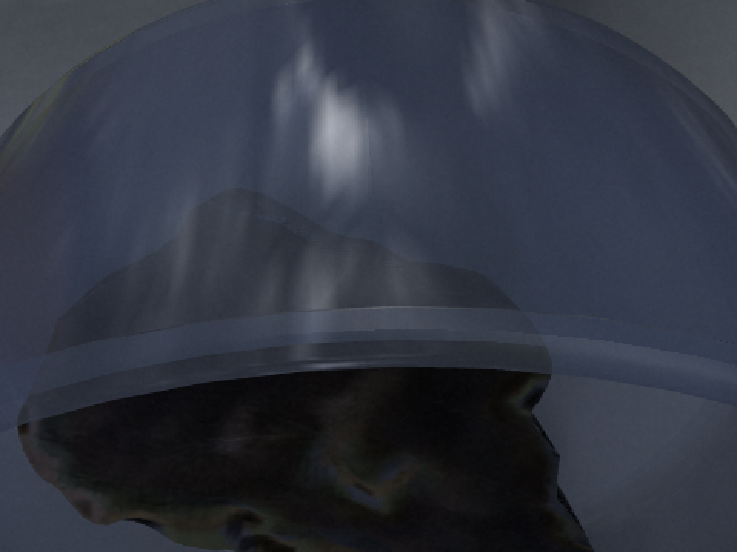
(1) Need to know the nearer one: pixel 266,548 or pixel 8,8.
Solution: Pixel 8,8.
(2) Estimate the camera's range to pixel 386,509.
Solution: 230 millimeters.
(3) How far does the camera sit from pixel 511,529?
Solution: 236 millimeters.
